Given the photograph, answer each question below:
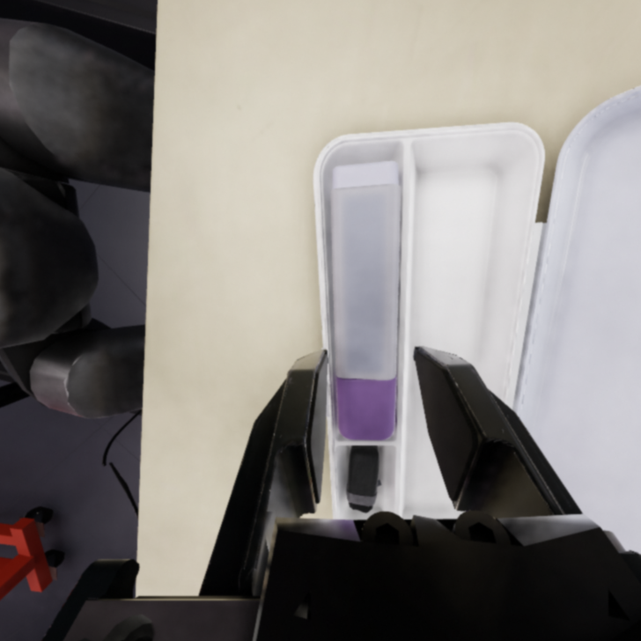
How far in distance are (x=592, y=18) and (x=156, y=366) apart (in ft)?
0.794

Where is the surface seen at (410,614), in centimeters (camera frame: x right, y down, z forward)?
(0.8, 2.5, 2.0)

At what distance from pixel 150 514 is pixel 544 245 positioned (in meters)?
0.272

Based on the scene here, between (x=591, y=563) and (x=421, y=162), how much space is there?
0.137 meters

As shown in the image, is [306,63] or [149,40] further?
[149,40]

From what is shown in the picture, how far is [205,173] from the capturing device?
0.486 feet

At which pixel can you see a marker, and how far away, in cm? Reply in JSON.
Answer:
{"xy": [355, 306], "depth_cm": 12.0}

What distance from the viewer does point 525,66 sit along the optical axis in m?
0.126

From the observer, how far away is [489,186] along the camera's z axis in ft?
0.428

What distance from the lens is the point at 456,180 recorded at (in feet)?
0.433

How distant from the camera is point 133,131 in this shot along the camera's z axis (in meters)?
0.278

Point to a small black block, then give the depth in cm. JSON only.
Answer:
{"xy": [357, 489], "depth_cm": 14.2}

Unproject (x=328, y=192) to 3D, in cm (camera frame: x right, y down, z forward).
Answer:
(0.5, -4.8, 12.8)

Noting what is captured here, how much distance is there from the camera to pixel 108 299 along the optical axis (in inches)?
40.02

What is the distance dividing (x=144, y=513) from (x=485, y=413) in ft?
0.761

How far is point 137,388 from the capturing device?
323 millimetres

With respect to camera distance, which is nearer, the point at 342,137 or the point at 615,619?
the point at 615,619

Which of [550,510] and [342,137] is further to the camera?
[342,137]

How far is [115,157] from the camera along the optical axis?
0.902 feet
